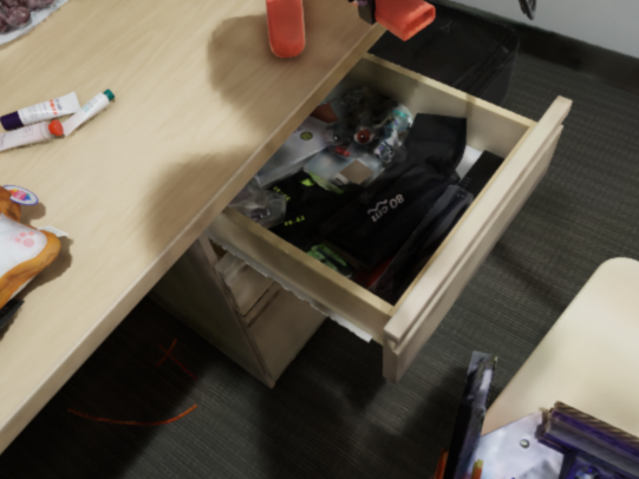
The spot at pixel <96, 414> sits 123.9 cm from the camera.
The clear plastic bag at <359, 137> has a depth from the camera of 82.1 cm.
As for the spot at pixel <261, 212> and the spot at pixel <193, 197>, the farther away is the spot at pixel <261, 212>.
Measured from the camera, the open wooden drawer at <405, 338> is 61.0 cm away.
